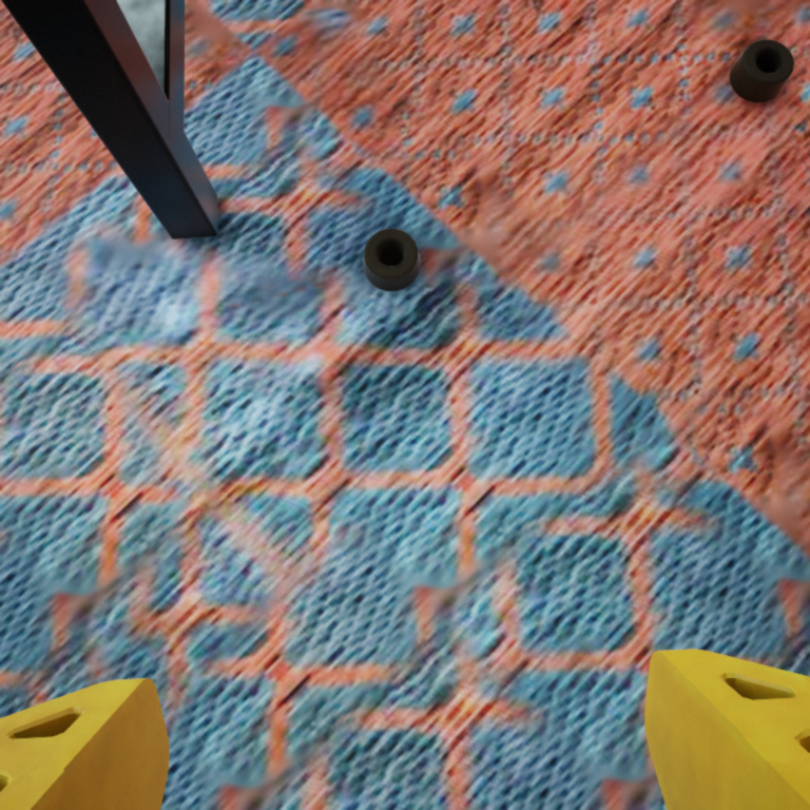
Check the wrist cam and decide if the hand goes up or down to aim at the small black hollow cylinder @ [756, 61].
up

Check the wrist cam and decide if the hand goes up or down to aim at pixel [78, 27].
up

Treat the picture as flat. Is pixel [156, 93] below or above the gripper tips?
above

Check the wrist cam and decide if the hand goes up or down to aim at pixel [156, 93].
up

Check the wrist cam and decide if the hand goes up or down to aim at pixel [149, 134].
up

